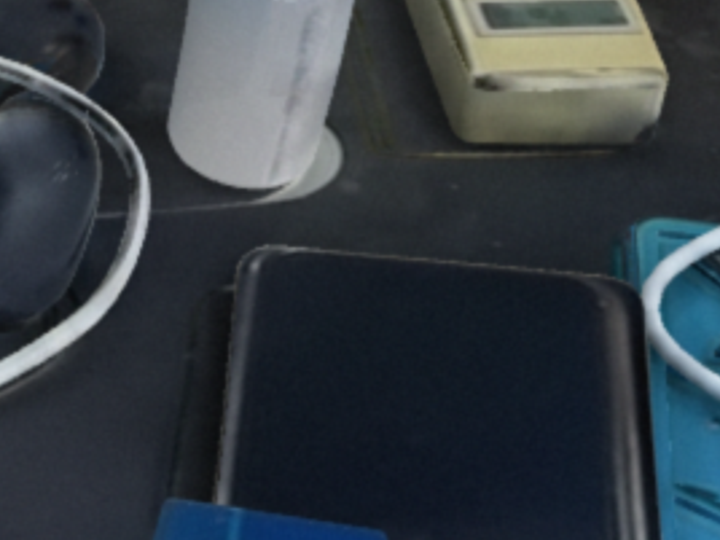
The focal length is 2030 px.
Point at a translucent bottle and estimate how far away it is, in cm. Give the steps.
Location: (267, 106)
Edge pixels: (185, 31), (340, 57)
Size in pixels = √((340 - 185)² + (57 - 31)²) = 157 px
True size ≈ 3.5 cm
Depth = focal length · true size / size in pixels = 2030 · 3.5 / 157 = 45.3 cm
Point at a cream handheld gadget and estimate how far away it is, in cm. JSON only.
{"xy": [498, 47], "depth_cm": 47.9}
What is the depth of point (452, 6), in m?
0.49
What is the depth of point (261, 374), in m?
0.41
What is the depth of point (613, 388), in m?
0.41
